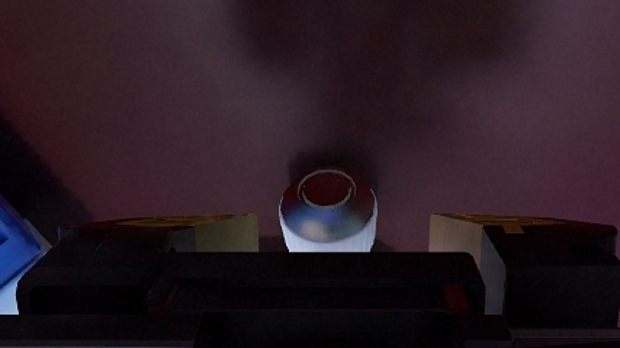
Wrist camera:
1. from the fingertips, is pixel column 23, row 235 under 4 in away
no
